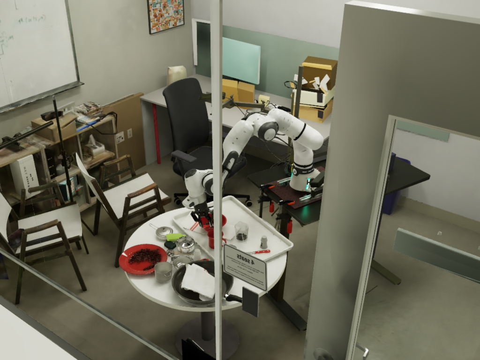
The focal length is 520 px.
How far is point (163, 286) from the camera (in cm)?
267.5
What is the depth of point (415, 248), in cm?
143.4
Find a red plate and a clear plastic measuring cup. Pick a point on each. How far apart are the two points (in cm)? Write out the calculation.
Red plate: pixel (133, 266), depth ≈ 280.5 cm
Clear plastic measuring cup: pixel (240, 230), depth ≈ 295.3 cm
Difference in the image plane ≈ 60.3 cm
Depth difference = 295.3 - 280.5 = 14.8 cm
Distance = √(difference in the image plane² + depth difference²) = √(60.3² + 14.8²) = 62.1 cm
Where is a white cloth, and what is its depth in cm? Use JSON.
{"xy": [198, 279], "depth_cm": 259.7}
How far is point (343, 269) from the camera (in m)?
1.738
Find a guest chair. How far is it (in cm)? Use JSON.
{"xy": [67, 221], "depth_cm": 371.0}
